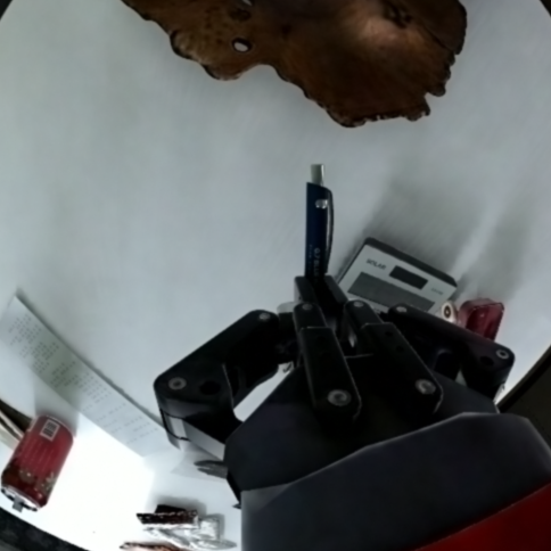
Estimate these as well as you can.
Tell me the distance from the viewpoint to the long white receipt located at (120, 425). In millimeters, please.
300 millimeters
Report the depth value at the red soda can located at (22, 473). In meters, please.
0.203 meters
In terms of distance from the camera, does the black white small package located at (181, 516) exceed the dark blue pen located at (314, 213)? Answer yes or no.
yes
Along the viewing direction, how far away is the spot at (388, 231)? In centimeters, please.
24.1 centimeters
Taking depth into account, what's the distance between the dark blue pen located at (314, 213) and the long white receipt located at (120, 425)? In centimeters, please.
32.5 centimeters
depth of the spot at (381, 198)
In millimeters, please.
229 millimeters
